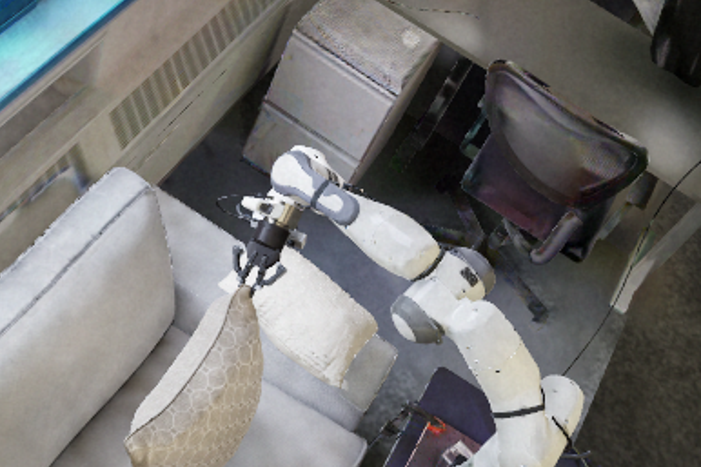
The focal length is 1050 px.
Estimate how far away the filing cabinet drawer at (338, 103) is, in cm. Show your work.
Actual size ~ 37.9 cm
Edge pixels: (279, 68), (381, 130)
Size in pixels = sqrt((381 - 279)**2 + (130 - 68)**2) = 119 px
Distance = focal length * actual size / size in pixels = 1050 * 37.9 / 119 = 334.4 cm
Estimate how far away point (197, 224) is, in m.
2.891
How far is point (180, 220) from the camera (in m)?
2.878
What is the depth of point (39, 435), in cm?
234.4
